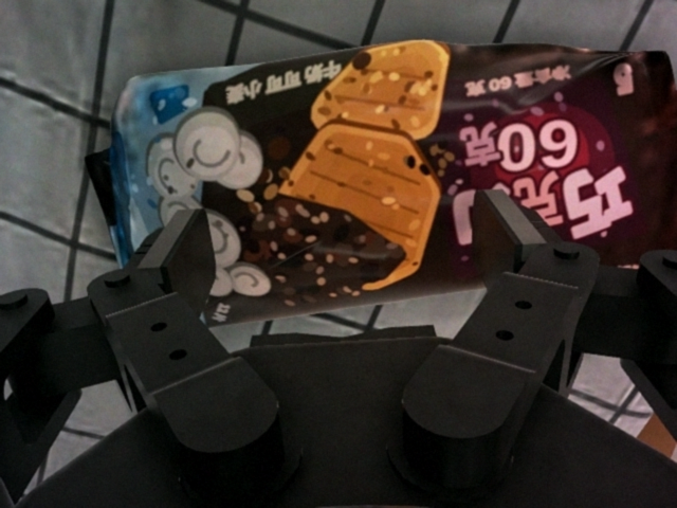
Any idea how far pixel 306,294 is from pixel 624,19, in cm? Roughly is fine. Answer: around 13 cm
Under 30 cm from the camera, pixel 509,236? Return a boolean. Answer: true
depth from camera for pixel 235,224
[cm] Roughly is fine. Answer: around 16 cm
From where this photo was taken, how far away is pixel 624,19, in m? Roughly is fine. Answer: around 0.17 m
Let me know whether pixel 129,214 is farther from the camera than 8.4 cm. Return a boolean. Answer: true
